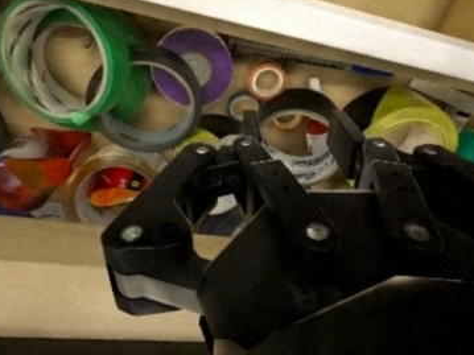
range to the small orange tape roll @ (270, 66) (m): 0.280
depth to the green tape roll @ (24, 78) (m): 0.231
lens-to-purple tape roll @ (211, 54) distance (m): 0.262
breadth of the small orange tape roll @ (270, 66) (m): 0.037
the dark grey tape roll @ (153, 54) camera distance (m): 0.232
